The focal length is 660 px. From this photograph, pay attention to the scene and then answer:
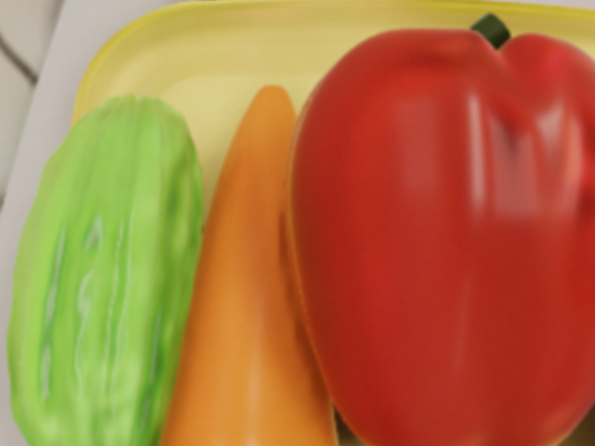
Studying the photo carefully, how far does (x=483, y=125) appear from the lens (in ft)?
0.359

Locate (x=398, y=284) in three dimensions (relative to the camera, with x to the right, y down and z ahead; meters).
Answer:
(0.017, 0.010, 0.113)

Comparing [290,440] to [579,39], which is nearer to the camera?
[290,440]

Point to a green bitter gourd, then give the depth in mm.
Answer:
(133, 200), 152 mm

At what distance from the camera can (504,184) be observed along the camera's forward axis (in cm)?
10.8

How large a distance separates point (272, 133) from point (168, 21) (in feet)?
0.215

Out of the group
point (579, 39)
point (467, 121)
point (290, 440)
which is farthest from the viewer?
point (579, 39)

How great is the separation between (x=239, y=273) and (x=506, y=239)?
7.0cm

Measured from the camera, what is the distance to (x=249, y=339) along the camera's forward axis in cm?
14.7

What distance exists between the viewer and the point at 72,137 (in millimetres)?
168

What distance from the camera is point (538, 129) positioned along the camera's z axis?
0.364ft

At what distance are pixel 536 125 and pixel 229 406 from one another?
3.37 inches

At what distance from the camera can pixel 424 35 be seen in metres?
0.122

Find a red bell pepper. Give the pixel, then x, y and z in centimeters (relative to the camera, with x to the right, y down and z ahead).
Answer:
(408,223), at (1.9, 0.0, 11.1)

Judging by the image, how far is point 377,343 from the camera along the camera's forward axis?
117 millimetres

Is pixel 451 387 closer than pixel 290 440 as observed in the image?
Yes

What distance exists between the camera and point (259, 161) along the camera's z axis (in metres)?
0.175

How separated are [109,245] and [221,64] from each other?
0.097 m

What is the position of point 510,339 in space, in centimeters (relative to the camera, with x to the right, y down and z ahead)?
(3.7, 2.0, 11.0)
